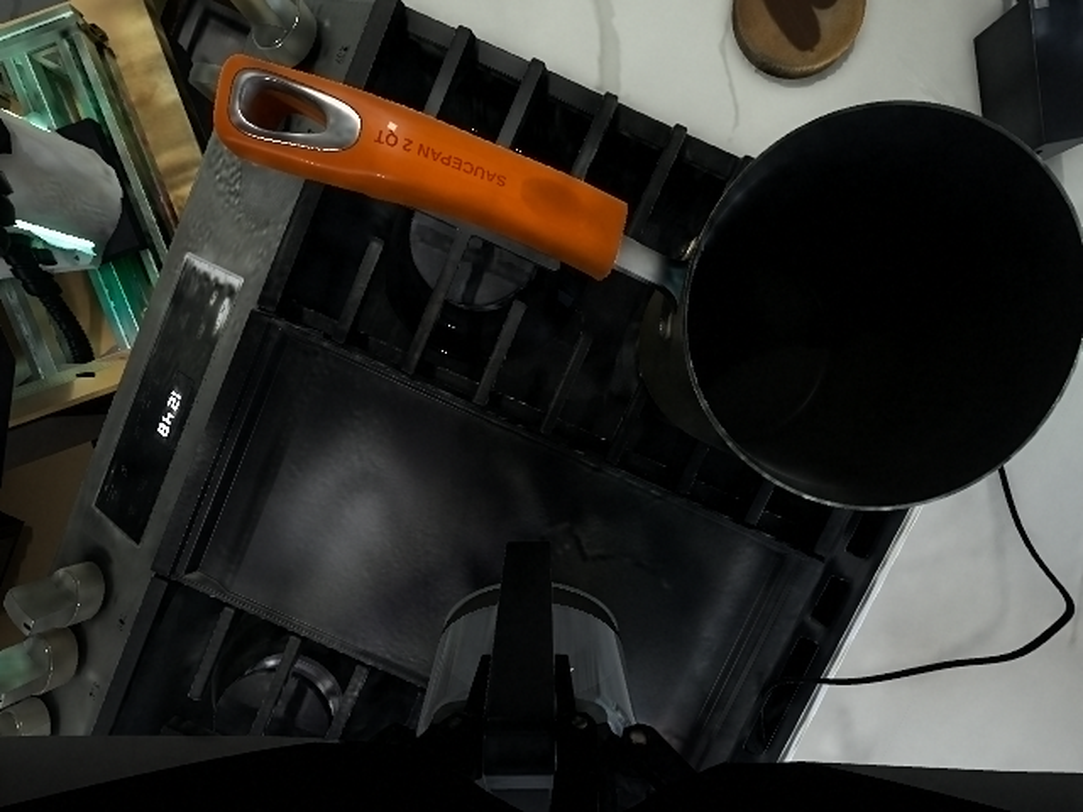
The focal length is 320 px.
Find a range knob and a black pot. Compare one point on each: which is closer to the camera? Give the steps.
Range knob: pixel (73, 582), depth ≈ 27.9 cm
Black pot: pixel (890, 281), depth ≈ 19.6 cm
Compare the depths: 19.6 < 27.9
Answer: black pot
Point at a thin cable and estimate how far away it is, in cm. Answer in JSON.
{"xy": [1046, 636], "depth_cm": 21.4}
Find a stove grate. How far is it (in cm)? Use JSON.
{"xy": [302, 219], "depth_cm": 24.8}
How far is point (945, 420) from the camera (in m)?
0.164
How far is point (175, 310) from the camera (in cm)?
29.3
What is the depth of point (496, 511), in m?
0.261
